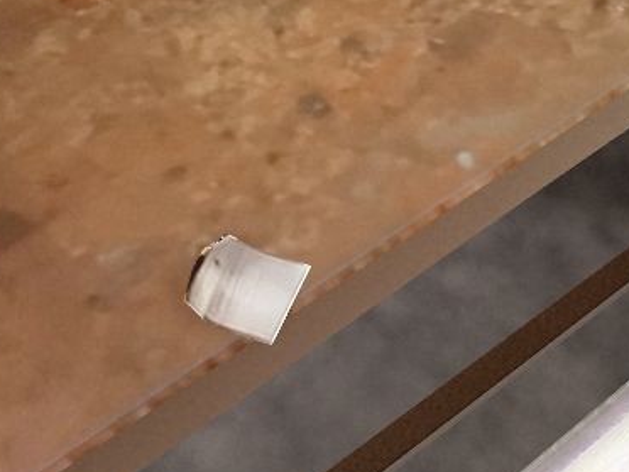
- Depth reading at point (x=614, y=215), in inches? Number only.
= 46.5
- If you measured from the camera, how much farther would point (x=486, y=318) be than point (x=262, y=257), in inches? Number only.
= 34.3
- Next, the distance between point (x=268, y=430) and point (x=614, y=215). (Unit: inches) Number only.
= 24.4
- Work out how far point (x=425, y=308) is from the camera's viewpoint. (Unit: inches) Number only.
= 42.3
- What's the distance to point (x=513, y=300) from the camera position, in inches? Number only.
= 43.0
